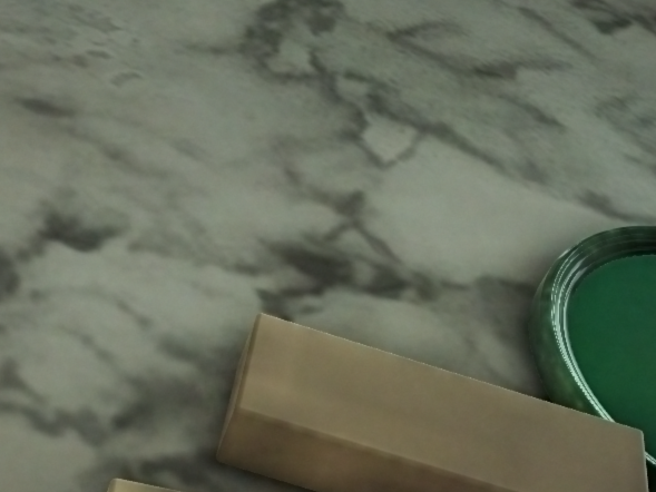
**Say the depth of the wooden block seen at [555, 466].
Options: 0.231 m | 0.055 m | 0.113 m | 0.027 m**
0.231 m

**Depth of the surface at [387, 491] from the viewer?
Options: 0.368 m | 0.598 m | 0.226 m | 0.973 m**
0.226 m

**Report the depth value at the surface at [530, 143].
Options: 0.730 m | 0.333 m**
0.333 m

**Could you tell me how far apart the wooden block seen at [555, 466] and the surface at [487, 396] really are?**
0.018 m

